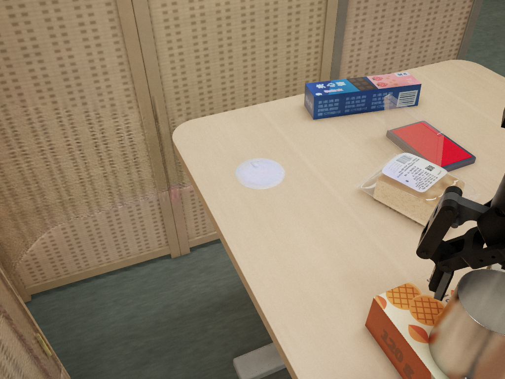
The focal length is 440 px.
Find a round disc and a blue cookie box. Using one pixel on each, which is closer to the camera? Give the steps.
Round disc: pixel (259, 177), depth ~ 68.2 cm
Blue cookie box: pixel (403, 87), depth ~ 80.8 cm
Compare the depths: 68.2 < 80.8
Closer: round disc
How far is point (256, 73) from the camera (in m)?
1.205
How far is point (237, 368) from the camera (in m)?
1.179
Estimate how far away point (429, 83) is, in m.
0.910
